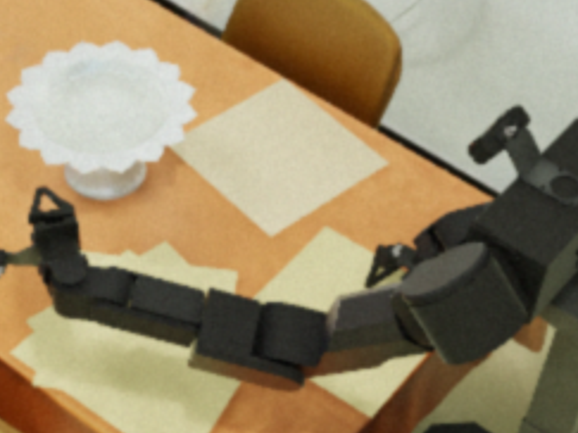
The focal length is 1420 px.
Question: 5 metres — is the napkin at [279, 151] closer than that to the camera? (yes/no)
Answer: yes

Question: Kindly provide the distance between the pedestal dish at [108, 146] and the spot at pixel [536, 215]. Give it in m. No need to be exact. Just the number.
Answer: 0.8

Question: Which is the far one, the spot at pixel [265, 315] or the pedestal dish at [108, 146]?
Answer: pedestal dish at [108, 146]

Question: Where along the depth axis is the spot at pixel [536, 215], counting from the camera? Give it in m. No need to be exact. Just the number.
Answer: 1.8

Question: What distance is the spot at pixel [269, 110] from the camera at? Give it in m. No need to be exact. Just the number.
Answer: 2.6

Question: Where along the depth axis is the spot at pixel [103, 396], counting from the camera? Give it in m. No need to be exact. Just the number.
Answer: 2.1

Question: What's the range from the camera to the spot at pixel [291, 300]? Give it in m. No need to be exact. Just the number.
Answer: 2.3

